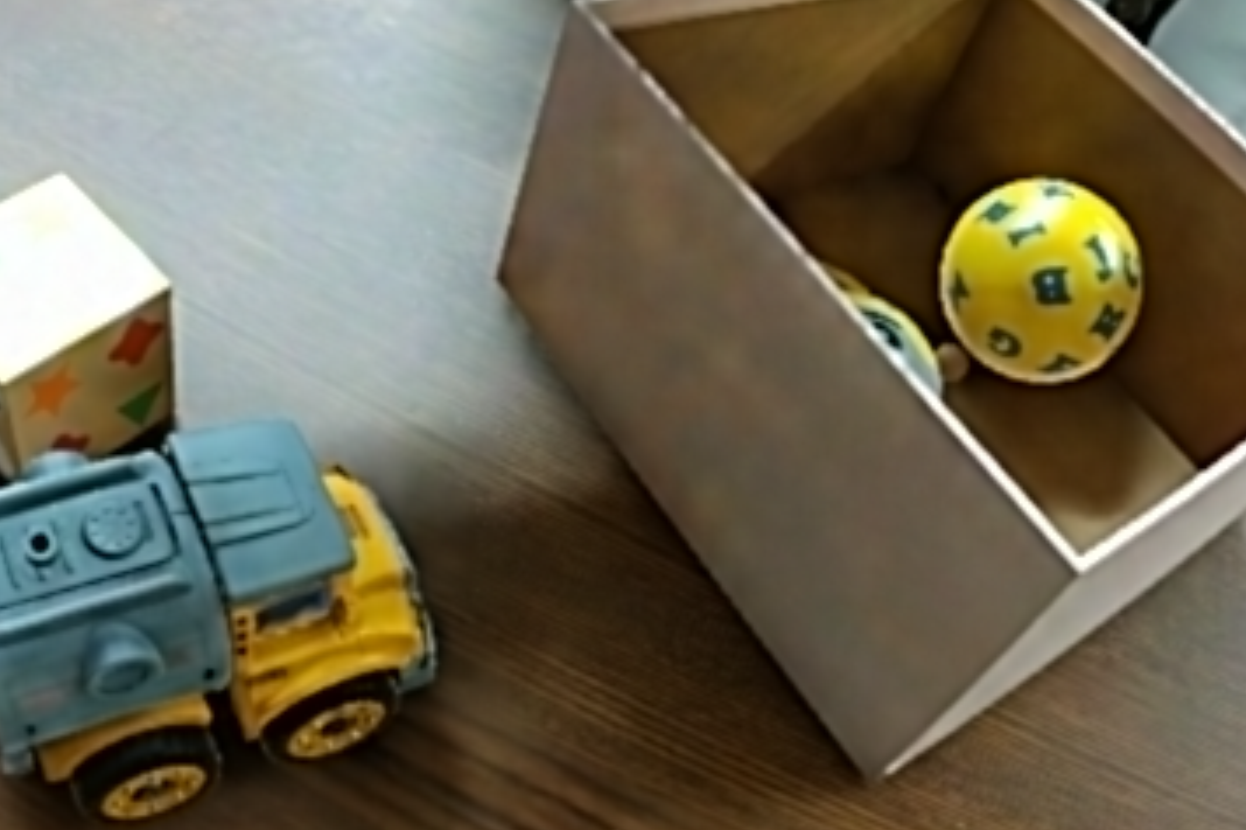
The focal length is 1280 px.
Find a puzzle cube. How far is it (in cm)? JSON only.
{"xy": [68, 376], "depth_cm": 27.4}
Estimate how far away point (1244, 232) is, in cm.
37.0
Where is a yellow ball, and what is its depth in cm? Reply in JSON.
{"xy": [1051, 250], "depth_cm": 36.9}
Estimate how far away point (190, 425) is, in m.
0.320
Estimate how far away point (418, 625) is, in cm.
27.3
